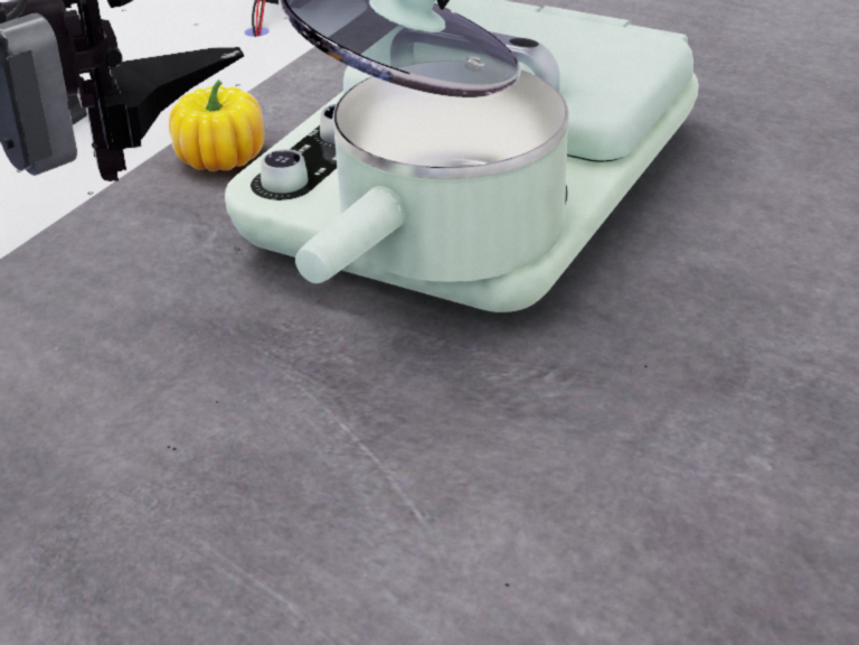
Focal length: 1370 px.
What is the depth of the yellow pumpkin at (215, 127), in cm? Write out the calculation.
True span ≈ 7.8 cm
Opposite edges: (172, 142), (261, 112)
Apparent span = sqrt((261 - 172)^2 + (142 - 112)^2) = 94 px
Distance from the camera = focal length * true span / apparent span = 1370 * 7.8 / 94 = 113.7 cm
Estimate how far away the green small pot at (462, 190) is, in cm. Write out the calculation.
True span ≈ 15.3 cm
Opposite edges: (337, 177), (565, 175)
Apparent span = sqrt((565 - 337)^2 + (177 - 175)^2) = 228 px
Distance from the camera = focal length * true span / apparent span = 1370 * 15.3 / 228 = 91.9 cm
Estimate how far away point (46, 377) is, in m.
0.93
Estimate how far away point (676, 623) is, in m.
0.74
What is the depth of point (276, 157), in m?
1.02
